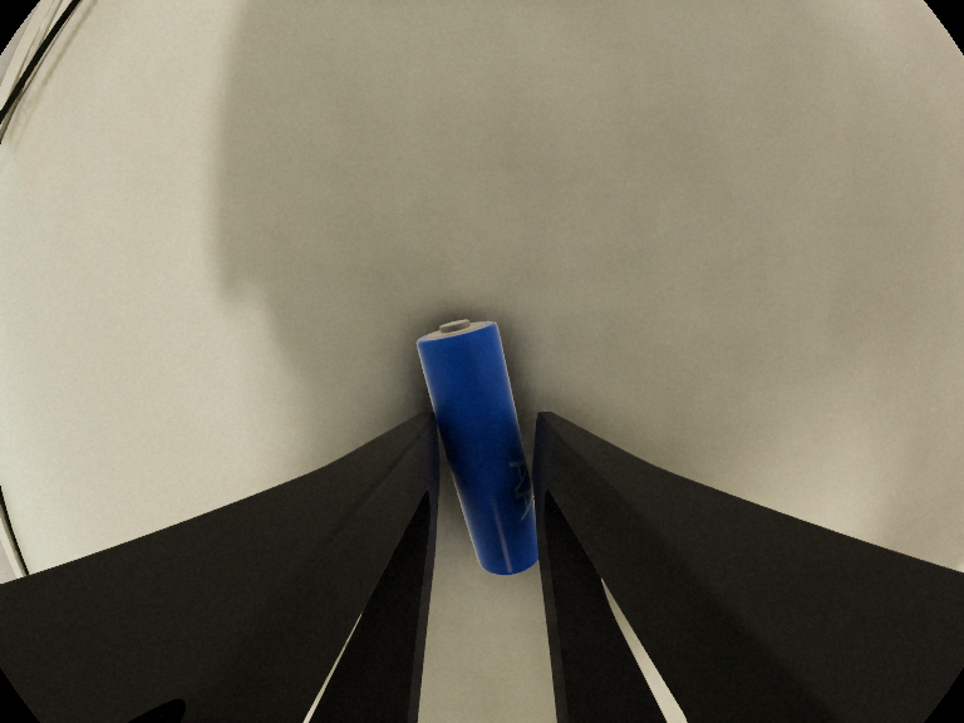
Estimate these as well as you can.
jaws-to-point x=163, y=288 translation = left 7.9cm, then up 3.0cm, then forward 1.4cm
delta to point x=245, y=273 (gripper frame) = left 5.1cm, then up 3.1cm, then forward 1.4cm
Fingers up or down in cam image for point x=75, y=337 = up
